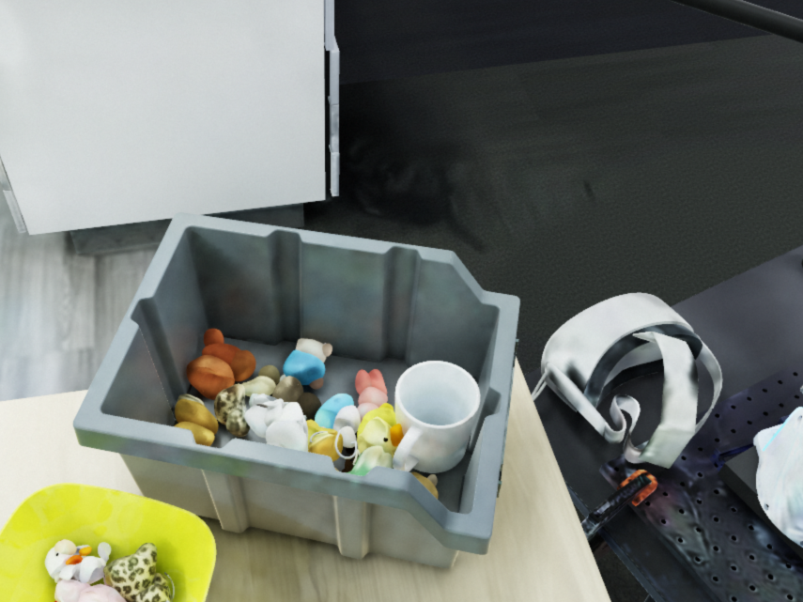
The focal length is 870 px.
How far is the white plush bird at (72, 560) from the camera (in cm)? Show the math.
True size ≈ 5.5 cm
Endpoints: (45, 560), (107, 562)
Size in pixels = √((107 − 45)² + (562 − 560)²) = 62 px
Depth = focal length × true size / size in pixels = 870 × 5.5 / 62 = 77.2 cm
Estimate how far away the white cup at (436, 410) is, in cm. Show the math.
True size ≈ 11.3 cm
Endpoints: (434, 473), (439, 360)
Size in pixels = √((439 − 434)² + (473 − 360)²) = 113 px
Depth = focal length × true size / size in pixels = 870 × 11.3 / 113 = 87.0 cm
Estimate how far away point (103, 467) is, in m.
0.899
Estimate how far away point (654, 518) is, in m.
0.950
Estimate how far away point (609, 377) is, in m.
1.025
